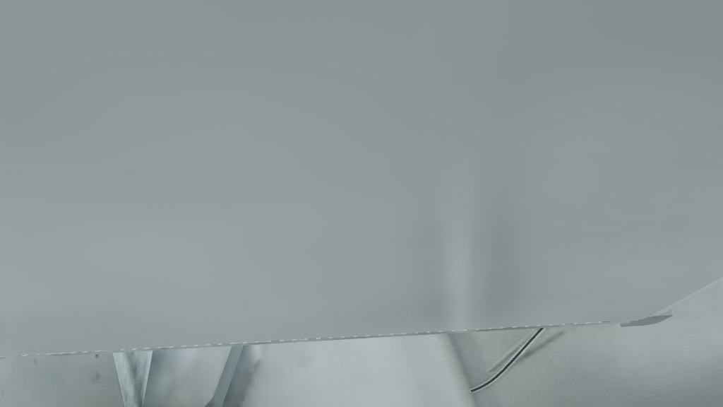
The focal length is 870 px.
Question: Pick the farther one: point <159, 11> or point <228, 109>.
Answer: That's point <228, 109>.

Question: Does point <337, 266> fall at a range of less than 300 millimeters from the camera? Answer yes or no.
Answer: no

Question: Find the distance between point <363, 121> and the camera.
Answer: I'd estimate 316 millimeters.

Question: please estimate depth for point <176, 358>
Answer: It's about 1337 millimeters away.

